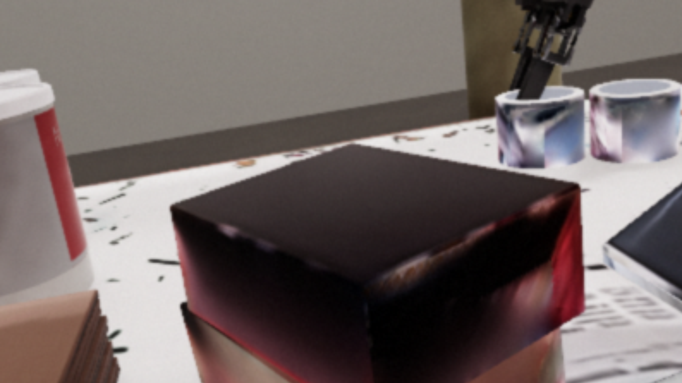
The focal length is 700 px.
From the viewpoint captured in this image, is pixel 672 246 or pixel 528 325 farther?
pixel 672 246

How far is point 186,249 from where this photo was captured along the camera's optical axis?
1.376ft

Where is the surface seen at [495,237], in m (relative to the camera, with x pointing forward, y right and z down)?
(0.331, 0.072, 0.022)

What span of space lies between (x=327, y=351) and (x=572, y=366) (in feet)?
0.663

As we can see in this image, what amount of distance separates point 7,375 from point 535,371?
294 mm

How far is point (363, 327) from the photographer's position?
290 millimetres

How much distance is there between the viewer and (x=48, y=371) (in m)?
0.381

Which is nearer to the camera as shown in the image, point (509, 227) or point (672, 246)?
point (509, 227)

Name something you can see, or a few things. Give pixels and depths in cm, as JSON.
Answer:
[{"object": "black-topped red box", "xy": [499, 256], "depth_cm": 33.5}]

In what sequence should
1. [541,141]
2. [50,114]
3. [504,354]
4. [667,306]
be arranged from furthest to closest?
[541,141]
[50,114]
[667,306]
[504,354]

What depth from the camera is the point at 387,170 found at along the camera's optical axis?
43.1 cm

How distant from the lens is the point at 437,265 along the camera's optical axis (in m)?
0.309

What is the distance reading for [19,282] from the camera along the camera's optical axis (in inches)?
23.30

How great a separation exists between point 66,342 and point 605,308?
1.210ft

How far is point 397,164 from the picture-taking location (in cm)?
44.3

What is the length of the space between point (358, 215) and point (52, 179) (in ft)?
1.191

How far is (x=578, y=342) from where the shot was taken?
0.473 m

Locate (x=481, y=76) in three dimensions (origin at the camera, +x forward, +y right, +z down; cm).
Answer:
(117.3, 23.1, -19.0)
